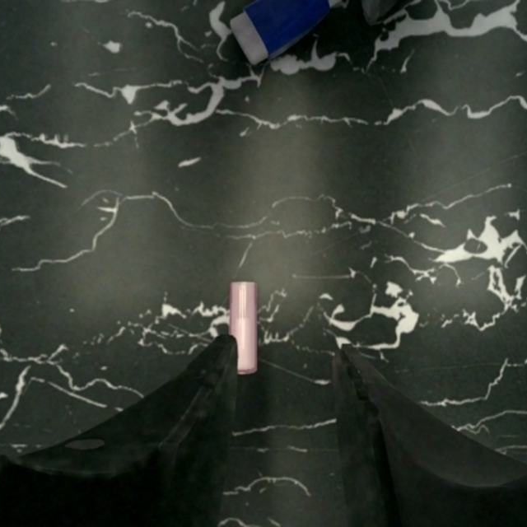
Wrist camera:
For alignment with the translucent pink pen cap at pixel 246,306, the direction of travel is left.
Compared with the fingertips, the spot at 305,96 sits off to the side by 0.2 inches to the right.
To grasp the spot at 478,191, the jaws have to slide right.
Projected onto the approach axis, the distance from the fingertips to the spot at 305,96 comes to 4.8 inches.
